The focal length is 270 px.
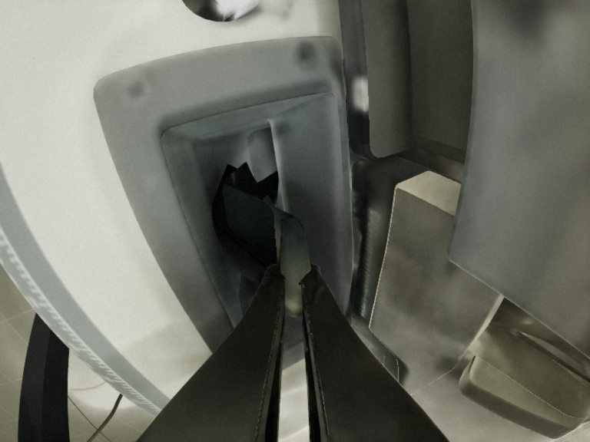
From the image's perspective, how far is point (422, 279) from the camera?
7.1 cm

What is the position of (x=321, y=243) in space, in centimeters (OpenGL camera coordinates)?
(1.2, -1.0, -12.0)

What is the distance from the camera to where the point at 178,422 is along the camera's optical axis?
31 mm

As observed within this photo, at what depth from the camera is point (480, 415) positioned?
0.206 ft

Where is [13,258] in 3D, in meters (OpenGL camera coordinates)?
(-0.084, -0.011, -0.049)

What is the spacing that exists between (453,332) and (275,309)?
5.2cm

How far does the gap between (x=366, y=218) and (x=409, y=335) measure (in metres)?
0.05

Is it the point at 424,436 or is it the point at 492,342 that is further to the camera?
the point at 492,342

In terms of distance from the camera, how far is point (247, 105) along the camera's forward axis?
0.209ft

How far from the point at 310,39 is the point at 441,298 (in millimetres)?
80

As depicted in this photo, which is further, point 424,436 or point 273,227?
point 273,227

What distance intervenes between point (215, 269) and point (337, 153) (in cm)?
5.8

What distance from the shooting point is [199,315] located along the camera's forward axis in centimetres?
8.2

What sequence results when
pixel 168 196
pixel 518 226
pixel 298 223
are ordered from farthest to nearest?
pixel 298 223 → pixel 168 196 → pixel 518 226

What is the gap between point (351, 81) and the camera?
7.5 cm

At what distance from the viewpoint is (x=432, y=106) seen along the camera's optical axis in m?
0.08

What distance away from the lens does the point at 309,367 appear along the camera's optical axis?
0.07 meters

